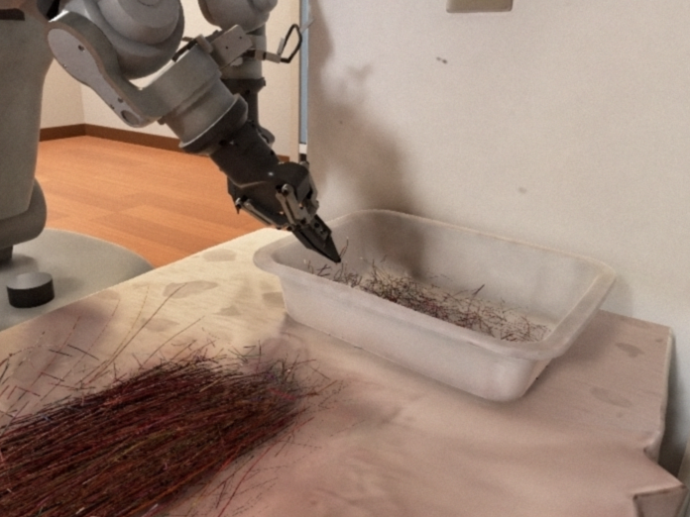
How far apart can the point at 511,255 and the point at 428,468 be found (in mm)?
346

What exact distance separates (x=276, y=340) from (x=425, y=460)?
23.2 cm

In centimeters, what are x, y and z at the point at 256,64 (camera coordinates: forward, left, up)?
(72.2, 12.1, 26.3)

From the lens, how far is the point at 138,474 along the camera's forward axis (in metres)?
0.400

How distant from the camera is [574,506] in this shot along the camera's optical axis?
0.430 metres

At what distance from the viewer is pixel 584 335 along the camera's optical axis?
2.205 ft

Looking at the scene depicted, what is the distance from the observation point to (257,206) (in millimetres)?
537

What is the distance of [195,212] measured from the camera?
6.782ft

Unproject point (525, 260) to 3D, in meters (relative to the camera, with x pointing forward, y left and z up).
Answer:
(0.709, -0.229, -0.002)

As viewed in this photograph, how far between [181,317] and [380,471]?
13.07 inches

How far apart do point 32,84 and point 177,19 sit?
42.6cm

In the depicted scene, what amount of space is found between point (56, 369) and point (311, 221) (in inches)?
11.97

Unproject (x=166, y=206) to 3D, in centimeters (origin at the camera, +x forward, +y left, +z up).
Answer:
(212.6, 70.7, 20.7)

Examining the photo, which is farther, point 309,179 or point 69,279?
point 69,279

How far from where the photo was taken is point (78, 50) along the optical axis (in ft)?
1.283

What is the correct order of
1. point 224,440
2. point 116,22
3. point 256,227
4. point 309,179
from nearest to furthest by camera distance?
point 116,22, point 224,440, point 309,179, point 256,227

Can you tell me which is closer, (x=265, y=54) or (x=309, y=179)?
(x=309, y=179)

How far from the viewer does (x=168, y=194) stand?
7.496 ft

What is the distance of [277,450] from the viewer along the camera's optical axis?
1.538ft

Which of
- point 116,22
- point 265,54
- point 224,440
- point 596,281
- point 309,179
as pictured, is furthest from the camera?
point 265,54

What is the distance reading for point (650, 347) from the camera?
2.141 feet

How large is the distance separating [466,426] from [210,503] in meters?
0.230
